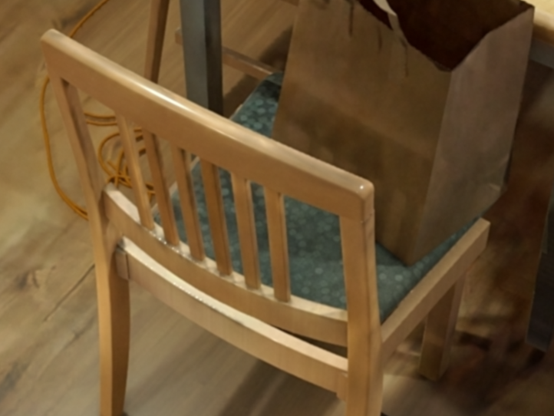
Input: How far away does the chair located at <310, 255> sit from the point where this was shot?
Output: 1.96 m
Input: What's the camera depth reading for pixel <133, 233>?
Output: 1.89 m
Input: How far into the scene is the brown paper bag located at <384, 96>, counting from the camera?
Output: 1.81 m
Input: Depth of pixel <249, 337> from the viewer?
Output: 1.93 m
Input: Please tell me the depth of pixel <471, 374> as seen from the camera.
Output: 2.39 m
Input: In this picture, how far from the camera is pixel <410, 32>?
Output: 1.94 m
